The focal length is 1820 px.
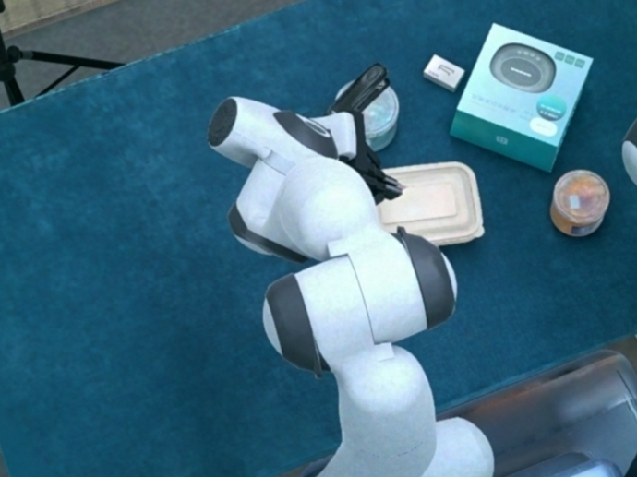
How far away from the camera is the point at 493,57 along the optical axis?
9.123ft

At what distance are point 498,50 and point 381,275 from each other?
2.875ft

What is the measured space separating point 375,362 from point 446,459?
0.262m

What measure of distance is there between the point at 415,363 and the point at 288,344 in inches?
5.77

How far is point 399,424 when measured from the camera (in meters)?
2.024

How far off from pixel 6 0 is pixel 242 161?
131.7cm

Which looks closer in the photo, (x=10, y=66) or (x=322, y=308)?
(x=322, y=308)

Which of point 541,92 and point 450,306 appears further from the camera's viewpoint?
point 541,92

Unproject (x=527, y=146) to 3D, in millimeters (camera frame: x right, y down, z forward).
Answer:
(318, -140, 2762)

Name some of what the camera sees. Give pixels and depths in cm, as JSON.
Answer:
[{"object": "clear round tub", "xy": [570, 226], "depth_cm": 273.7}, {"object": "black stapler", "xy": [362, 91], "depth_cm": 273.1}]

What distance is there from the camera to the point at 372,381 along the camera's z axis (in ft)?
6.587

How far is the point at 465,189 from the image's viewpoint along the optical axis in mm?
2730

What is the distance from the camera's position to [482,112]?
274.4cm

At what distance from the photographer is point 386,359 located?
2.018m

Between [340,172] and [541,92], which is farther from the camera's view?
[541,92]

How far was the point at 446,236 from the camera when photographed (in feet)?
8.839

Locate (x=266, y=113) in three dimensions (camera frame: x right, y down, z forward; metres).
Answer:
(-0.069, -0.166, 2.405)

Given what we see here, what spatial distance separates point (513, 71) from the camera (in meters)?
2.771
